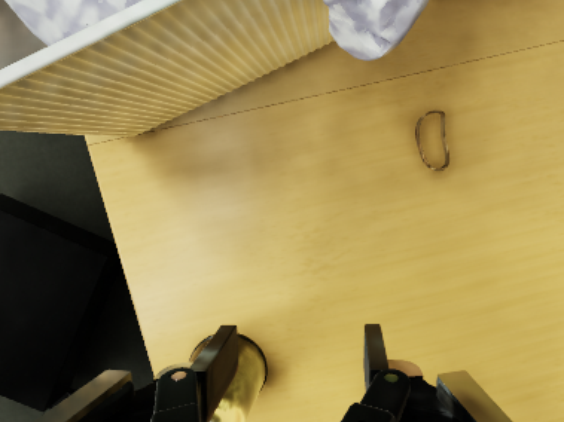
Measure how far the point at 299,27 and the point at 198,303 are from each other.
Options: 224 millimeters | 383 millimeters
224 millimeters
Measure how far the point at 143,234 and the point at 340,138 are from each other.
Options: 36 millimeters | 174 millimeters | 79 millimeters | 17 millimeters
174 millimeters
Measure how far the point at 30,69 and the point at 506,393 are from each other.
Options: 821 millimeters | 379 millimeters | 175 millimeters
379 millimeters
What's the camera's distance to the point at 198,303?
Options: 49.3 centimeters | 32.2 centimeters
32.2 centimeters
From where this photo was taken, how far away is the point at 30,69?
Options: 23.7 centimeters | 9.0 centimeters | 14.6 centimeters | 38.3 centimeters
14.6 centimeters
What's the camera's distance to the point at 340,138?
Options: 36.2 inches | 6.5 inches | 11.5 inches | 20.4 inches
11.5 inches
